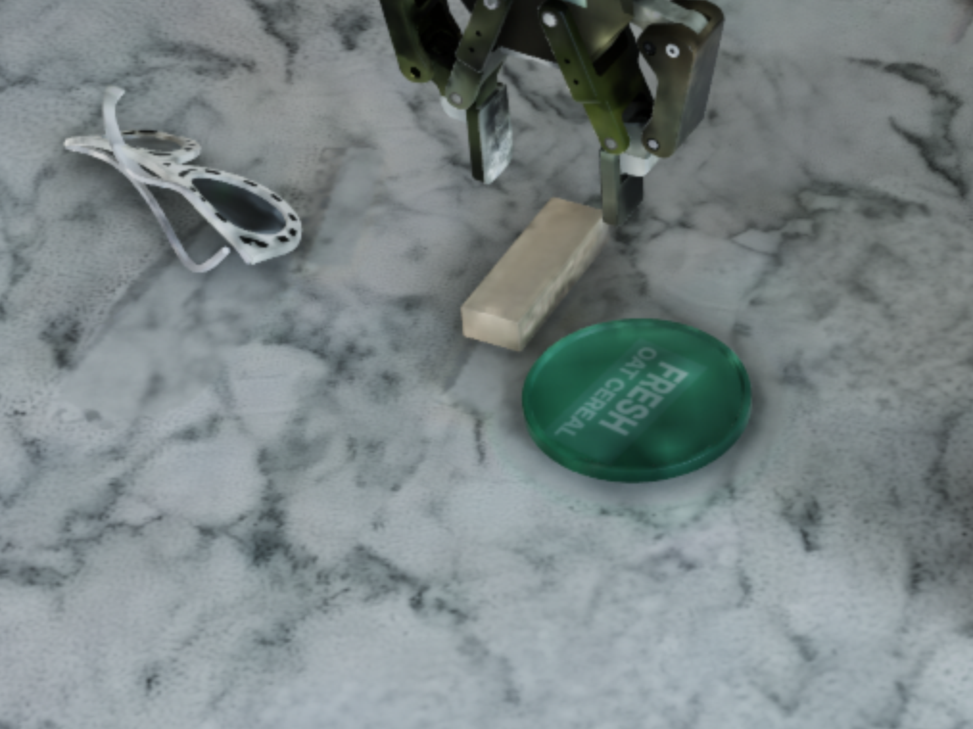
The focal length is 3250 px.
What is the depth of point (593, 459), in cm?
117.6
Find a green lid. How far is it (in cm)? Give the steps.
Position in the image: (601, 384)
Opposite edges: (522, 400), (751, 400)
Size in the image = 751 - 522 = 229 px
Actual size ≈ 8.5 cm
Distance = focal length × actual size / size in the image = 3250 × 8.5 / 229 = 120.6 cm
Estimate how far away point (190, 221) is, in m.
1.303
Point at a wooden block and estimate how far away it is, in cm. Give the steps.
Position in the image: (540, 250)
Opposite edges: (506, 251), (563, 296)
Size in the image = √((563 - 506)² + (296 - 251)²) = 73 px
Actual size ≈ 2.8 cm
Distance = focal length × actual size / size in the image = 3250 × 2.8 / 73 = 124.7 cm
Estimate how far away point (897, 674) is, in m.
1.094
